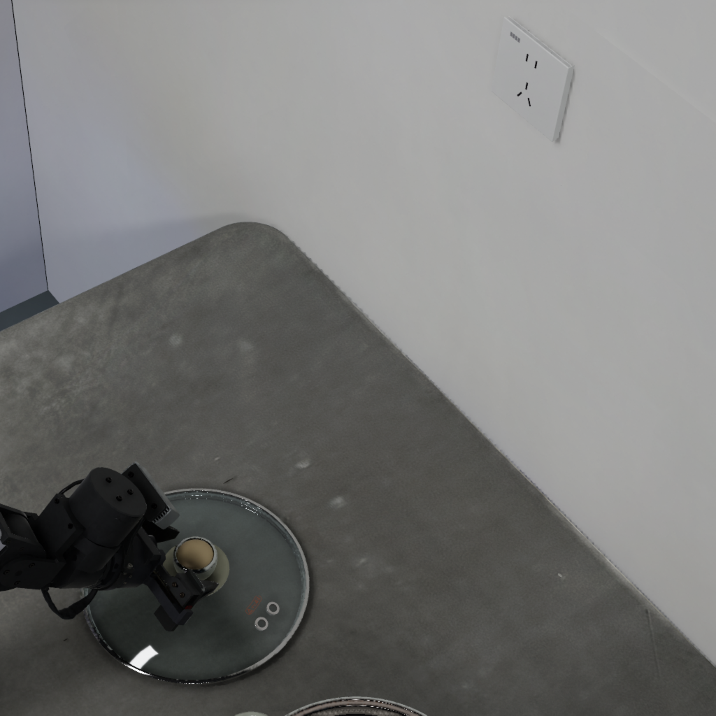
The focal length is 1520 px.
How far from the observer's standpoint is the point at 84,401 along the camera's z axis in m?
1.75

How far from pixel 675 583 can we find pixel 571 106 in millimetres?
521

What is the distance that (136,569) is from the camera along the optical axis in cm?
144.2

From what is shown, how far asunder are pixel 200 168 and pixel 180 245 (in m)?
0.20

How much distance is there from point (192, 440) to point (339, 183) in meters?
0.34

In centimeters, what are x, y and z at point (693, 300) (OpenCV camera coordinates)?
(29.8, -5.1, 135.2)

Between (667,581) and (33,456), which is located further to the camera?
(33,456)

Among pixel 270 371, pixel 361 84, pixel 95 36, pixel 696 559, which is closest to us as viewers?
pixel 696 559

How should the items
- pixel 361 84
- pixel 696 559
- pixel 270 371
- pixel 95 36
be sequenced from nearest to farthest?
pixel 696 559 → pixel 361 84 → pixel 270 371 → pixel 95 36

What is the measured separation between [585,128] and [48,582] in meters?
0.63

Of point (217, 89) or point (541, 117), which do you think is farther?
point (217, 89)

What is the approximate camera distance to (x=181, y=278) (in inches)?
74.04

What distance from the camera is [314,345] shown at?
182.5 centimetres

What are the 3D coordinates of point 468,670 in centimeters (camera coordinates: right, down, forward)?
(11.3, 31.9, 155.4)

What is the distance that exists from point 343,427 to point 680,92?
0.64m

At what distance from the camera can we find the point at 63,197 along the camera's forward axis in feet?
8.44

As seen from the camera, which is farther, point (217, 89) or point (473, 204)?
point (217, 89)

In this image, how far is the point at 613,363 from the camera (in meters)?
1.49

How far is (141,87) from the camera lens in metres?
2.11

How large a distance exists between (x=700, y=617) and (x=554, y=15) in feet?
2.09

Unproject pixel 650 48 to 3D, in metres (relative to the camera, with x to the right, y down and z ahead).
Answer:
(0.241, -0.255, 1.255)

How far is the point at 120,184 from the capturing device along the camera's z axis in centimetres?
233.6

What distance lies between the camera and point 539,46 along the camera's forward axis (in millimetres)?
1355
